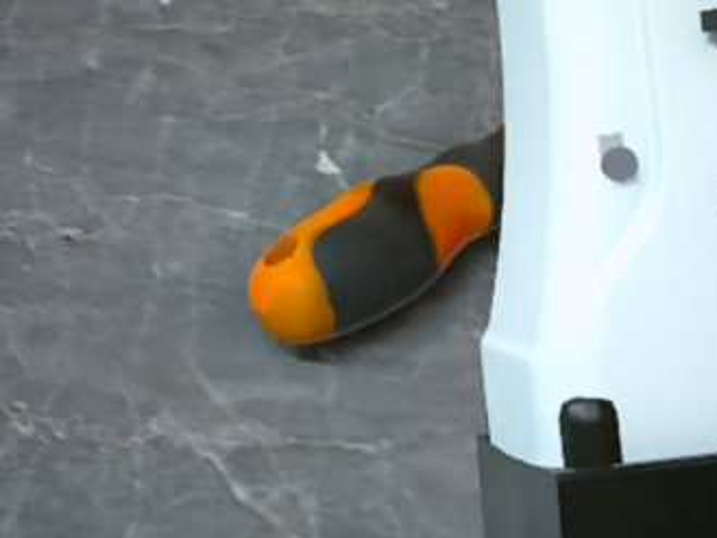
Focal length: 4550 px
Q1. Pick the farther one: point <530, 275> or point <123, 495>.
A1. Point <123, 495>.

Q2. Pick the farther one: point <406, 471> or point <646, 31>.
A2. Point <406, 471>.

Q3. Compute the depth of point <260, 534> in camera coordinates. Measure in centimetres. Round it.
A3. 88 cm.

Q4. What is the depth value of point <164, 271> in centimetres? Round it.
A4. 93 cm.

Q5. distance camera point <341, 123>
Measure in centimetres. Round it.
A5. 96 cm.

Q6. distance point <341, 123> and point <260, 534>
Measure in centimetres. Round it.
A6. 12 cm.

